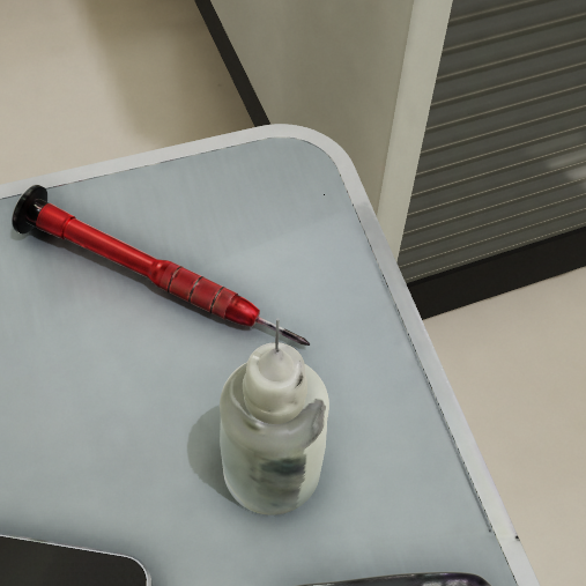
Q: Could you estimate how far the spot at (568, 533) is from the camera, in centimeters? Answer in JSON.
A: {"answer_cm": 58.6}
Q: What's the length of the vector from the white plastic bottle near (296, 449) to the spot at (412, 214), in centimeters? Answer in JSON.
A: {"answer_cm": 29.4}
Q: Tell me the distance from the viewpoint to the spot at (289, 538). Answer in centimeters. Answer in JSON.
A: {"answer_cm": 31.1}
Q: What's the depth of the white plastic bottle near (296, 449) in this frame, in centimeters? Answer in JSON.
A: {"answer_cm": 27.5}
